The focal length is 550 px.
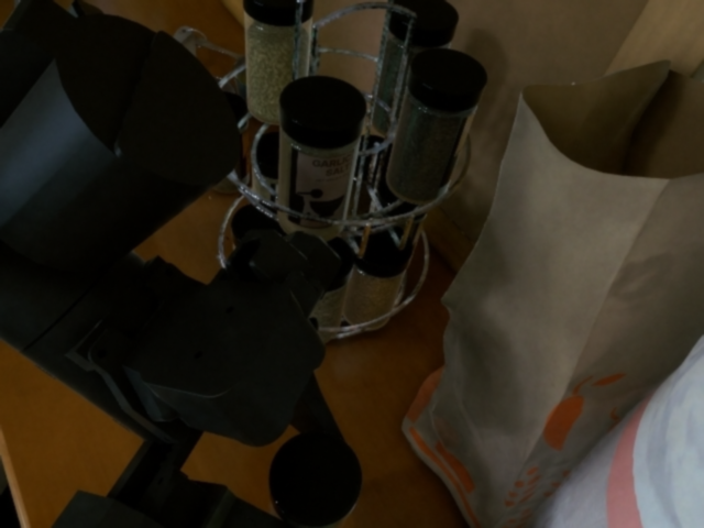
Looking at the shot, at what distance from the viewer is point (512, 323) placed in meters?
0.279

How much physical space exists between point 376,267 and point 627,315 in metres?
0.185

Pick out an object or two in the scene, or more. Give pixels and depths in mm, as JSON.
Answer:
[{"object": "spice jar", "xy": [419, 140], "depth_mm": 325}, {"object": "wire spice rack", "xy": [355, 222], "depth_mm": 311}]

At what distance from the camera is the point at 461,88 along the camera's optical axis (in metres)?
0.298

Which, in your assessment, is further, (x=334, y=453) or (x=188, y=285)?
(x=334, y=453)

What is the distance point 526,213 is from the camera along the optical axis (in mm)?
241

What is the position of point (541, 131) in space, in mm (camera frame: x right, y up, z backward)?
(75, 52, -215)

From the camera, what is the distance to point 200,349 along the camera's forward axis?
18.5cm

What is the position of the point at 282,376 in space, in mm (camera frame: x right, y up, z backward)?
(-23, -38, -183)

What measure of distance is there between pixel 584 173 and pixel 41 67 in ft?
0.573

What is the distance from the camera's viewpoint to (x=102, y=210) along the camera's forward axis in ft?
0.501

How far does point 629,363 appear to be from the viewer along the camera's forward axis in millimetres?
252

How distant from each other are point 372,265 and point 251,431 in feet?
0.712

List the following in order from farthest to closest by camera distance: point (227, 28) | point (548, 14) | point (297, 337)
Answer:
point (227, 28), point (548, 14), point (297, 337)

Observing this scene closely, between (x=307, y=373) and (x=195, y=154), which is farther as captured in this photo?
(x=307, y=373)

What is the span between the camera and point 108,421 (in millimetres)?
397

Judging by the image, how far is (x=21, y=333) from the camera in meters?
0.195

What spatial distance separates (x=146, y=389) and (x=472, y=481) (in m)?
0.248
